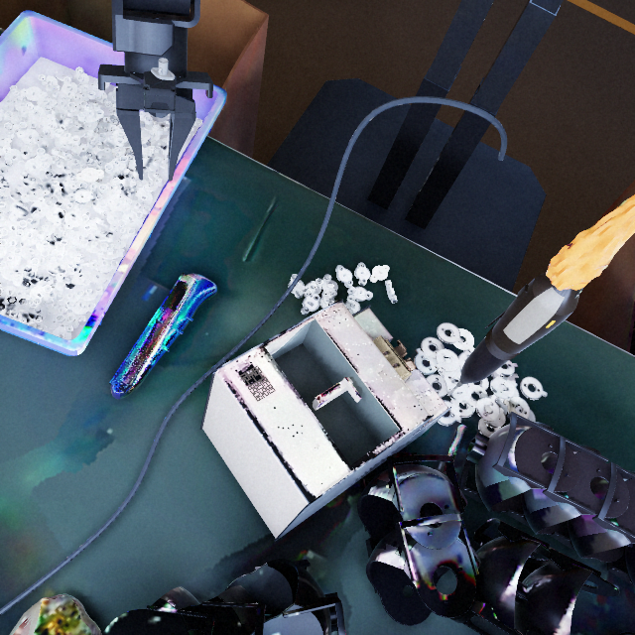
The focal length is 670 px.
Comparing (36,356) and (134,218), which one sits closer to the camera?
(36,356)

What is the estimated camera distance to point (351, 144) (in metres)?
0.549

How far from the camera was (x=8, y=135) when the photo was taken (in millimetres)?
719

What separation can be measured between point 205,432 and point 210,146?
0.363 meters

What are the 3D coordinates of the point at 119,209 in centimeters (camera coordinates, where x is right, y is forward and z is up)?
(-20.8, 70.5, 11.3)

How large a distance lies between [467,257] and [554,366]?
2.406ft

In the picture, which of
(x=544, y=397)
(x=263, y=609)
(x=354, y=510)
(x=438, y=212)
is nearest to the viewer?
(x=263, y=609)

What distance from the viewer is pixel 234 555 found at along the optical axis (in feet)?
1.958

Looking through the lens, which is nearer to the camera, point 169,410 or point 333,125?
point 169,410

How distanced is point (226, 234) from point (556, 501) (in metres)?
0.438

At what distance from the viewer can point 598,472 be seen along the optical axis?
24.43 inches

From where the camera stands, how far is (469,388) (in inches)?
28.51

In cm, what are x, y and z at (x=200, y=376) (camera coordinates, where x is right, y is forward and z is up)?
(-11.6, 66.9, -5.9)

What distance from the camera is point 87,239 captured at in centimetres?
68.7

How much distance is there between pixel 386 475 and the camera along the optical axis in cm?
58.9

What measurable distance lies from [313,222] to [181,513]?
364 millimetres

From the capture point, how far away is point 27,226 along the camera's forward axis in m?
0.680
